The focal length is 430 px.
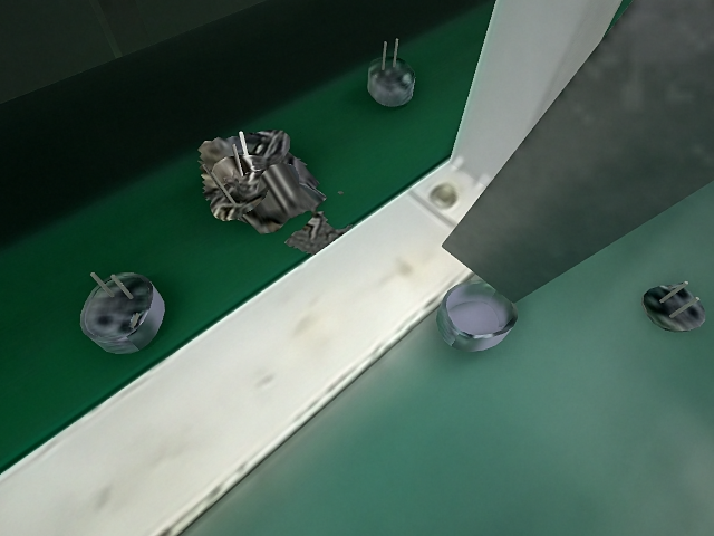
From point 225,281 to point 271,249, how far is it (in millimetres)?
23

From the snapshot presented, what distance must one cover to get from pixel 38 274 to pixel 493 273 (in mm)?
176

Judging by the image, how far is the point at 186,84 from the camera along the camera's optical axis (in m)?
0.24

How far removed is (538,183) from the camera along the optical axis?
0.236ft

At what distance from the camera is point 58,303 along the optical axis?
0.17 meters

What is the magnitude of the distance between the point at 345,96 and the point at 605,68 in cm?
20.3

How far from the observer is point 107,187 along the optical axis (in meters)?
0.20

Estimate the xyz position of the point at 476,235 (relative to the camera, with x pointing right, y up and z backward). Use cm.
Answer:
(2.6, 0.7, -9.2)

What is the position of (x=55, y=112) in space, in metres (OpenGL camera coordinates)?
(-0.157, 0.081, -0.224)

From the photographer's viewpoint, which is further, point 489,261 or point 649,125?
point 489,261

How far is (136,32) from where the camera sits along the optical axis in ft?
1.76

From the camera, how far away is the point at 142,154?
0.21m

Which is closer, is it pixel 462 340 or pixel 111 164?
pixel 462 340

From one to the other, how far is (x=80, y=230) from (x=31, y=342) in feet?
0.17

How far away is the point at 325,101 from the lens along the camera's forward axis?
236 millimetres

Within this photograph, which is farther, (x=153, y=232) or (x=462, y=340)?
(x=153, y=232)

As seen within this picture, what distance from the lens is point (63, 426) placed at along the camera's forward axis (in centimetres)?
14.3

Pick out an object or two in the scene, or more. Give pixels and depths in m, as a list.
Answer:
- short grey cylinder [481, 308]: 0.167 m
- mottled grey disc [669, 302]: 0.172 m
